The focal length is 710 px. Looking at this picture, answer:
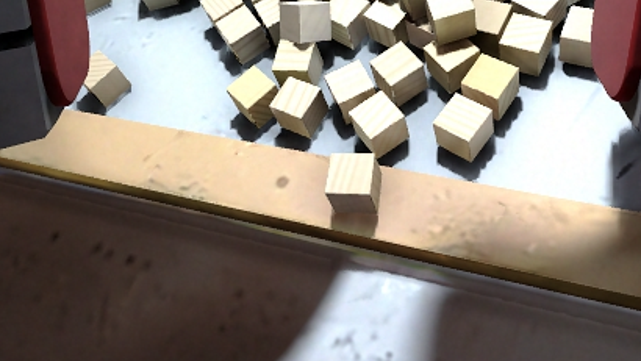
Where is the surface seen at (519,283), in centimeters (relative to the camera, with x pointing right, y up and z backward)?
(4.3, -2.2, -15.3)

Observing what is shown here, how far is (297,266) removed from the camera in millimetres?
167

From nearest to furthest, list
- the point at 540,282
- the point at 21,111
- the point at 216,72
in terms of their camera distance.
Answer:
the point at 21,111 < the point at 540,282 < the point at 216,72

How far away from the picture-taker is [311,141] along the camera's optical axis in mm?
182

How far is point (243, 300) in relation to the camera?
0.547 ft

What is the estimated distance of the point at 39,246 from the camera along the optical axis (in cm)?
18.8

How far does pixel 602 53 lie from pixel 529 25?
0.142 feet

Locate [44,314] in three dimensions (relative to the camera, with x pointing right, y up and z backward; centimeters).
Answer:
(-6.8, -3.3, -17.8)

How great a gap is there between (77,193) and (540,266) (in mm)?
121

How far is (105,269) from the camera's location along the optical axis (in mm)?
180

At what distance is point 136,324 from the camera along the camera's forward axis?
6.72 inches

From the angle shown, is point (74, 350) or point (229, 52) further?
point (229, 52)

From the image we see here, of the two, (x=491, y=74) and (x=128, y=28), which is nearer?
(x=491, y=74)

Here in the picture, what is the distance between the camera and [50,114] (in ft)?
0.391

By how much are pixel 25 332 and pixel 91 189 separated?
39mm

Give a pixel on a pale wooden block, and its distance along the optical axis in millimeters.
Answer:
(361, 169), 153 millimeters

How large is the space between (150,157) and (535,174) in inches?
3.74

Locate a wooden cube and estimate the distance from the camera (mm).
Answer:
(452,5), 166 mm

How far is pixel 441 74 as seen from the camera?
0.570ft
